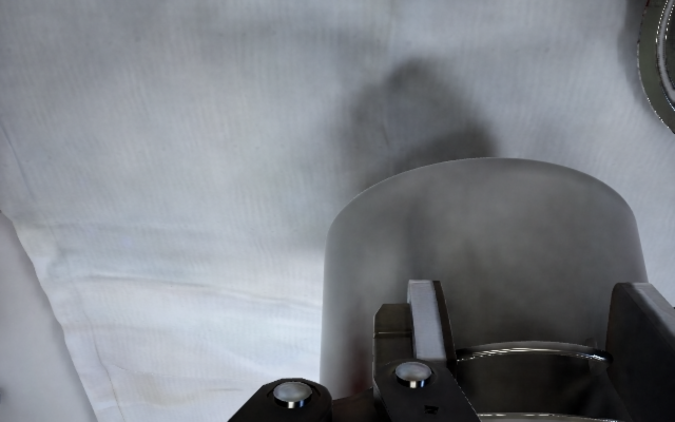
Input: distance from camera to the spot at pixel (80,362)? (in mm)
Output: Roughly 349 millimeters from the viewpoint.
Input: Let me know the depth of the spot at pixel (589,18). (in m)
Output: It's about 0.220 meters away.
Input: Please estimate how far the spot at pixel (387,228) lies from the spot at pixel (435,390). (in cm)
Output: The distance is about 8.3 centimeters.
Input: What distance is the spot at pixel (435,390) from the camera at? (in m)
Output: Depth: 0.116 meters.
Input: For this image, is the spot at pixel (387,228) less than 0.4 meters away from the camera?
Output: Yep
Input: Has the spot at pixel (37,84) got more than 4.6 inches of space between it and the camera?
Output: Yep
